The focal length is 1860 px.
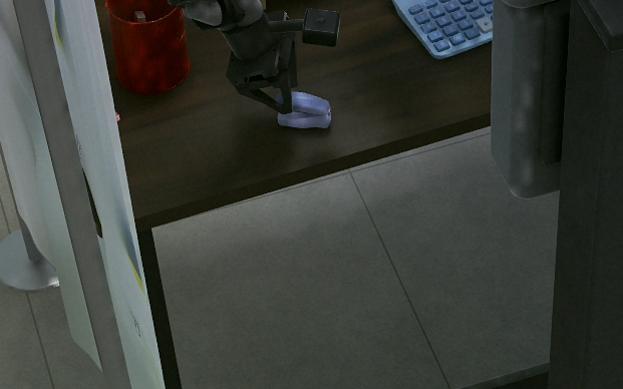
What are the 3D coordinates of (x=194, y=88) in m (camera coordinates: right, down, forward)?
(-0.151, -0.136, 2.391)

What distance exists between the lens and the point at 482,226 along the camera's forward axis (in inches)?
125.19

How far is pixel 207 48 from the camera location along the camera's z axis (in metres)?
2.440

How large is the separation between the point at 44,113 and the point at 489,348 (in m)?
1.549

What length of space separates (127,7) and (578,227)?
0.724m

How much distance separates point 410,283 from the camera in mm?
3106

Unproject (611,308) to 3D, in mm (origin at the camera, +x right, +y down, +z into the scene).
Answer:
(327, 124, 2023)

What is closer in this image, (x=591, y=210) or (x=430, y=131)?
(x=591, y=210)

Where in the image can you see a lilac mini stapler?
(312,113)

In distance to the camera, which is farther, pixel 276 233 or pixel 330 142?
pixel 276 233

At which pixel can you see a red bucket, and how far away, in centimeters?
(144,65), 235.2 centimeters

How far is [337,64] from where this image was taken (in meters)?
2.405

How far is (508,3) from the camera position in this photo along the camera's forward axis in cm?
186.2

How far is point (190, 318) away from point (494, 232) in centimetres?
53.9

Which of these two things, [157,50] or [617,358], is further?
[157,50]

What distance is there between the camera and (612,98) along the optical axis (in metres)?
1.773

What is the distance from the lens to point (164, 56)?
7.706 ft

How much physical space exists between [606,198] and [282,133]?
1.855 feet

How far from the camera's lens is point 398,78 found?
238.2 cm
